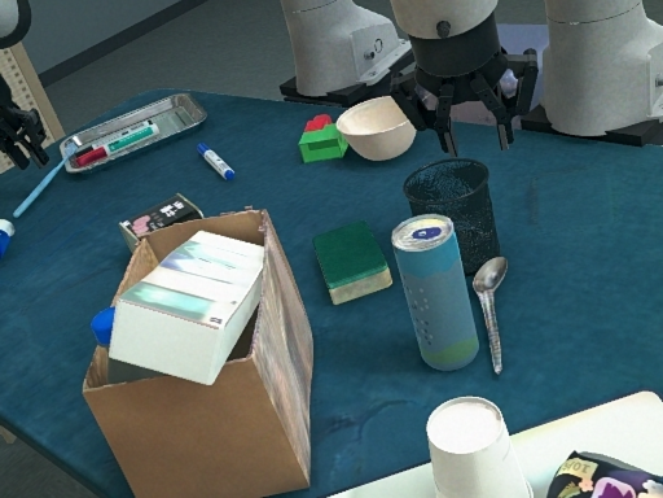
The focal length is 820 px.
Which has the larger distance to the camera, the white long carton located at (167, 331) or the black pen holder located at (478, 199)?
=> It's the black pen holder.
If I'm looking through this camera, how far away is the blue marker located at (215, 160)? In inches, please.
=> That's 49 in.
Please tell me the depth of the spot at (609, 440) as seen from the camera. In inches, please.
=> About 25 in from the camera.
